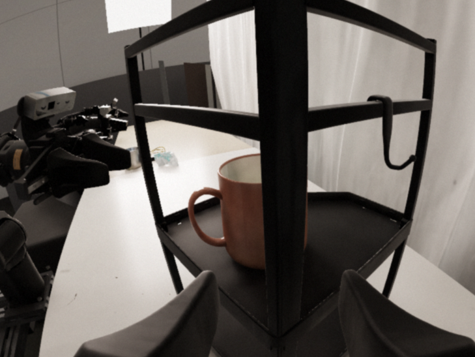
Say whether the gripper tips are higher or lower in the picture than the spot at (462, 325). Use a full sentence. The gripper tips are higher in the picture.
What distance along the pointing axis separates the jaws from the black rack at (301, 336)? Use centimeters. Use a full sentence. The fingertips would come level with the black rack at (301, 336) after a forward move of 5.3 cm.
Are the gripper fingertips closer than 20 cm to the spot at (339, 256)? Yes.
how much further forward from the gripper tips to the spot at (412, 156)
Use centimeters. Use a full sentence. Only counting the approach direction, the spot at (412, 156) is forward of the fingertip plane by 7.7 cm.
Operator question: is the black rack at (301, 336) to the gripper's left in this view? No.
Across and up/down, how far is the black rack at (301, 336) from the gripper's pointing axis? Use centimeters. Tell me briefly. You'd move 2.0 cm right and 8.6 cm down.
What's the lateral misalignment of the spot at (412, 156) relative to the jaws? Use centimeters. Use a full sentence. Lining my fingers up with the spot at (412, 156) takes a sideways move of 9.4 cm right.
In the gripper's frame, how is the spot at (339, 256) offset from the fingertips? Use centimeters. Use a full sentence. Move the gripper 6.5 cm right, 6.4 cm down and 14.1 cm forward.
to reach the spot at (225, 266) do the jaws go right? No.
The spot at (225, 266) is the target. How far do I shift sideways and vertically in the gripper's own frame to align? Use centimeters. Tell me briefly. You'd move 5.0 cm left and 6.9 cm down.
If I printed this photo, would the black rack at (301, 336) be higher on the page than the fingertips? No.
